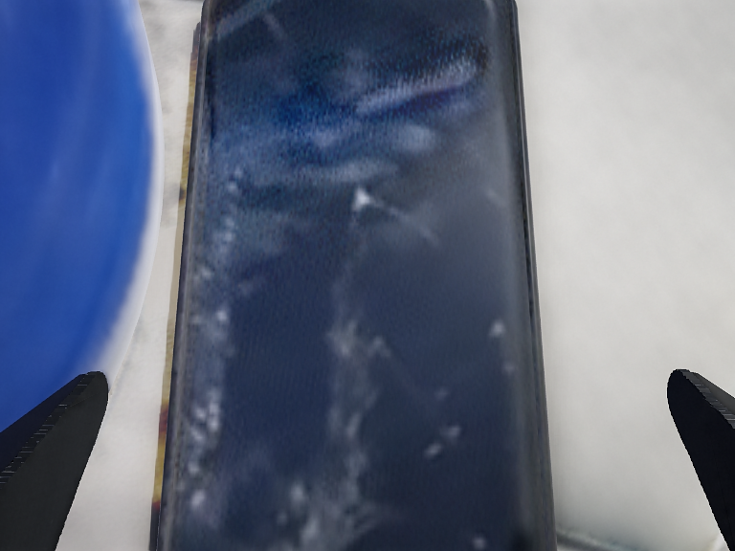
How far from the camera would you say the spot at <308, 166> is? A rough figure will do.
Maybe 17 centimeters.

